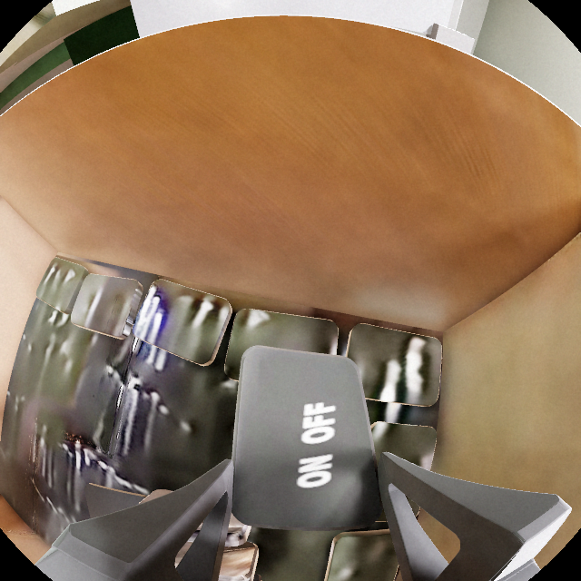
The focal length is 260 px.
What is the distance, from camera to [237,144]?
93 mm

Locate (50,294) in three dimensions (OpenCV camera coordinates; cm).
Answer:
(-29.9, 0.5, 22.4)

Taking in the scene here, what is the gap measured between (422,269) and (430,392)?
0.114 m

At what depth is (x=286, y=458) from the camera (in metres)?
0.093

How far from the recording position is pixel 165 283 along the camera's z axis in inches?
8.99

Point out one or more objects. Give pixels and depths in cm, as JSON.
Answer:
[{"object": "dark rounded rectangular slab", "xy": [382, 358], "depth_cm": 19.9}]

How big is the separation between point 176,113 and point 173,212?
73 mm

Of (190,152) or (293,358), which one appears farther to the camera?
(293,358)

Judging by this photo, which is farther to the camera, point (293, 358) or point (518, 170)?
point (293, 358)

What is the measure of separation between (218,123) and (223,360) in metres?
0.181

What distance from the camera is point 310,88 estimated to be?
0.217ft

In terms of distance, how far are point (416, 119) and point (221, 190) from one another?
0.308 feet

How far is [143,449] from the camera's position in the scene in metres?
0.173

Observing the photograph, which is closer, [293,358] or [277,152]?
[277,152]

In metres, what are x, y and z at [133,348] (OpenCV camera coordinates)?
(-0.150, 0.055, 0.213)

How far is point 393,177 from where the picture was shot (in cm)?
9.2

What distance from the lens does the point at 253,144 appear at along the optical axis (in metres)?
0.092

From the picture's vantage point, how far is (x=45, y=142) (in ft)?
0.294
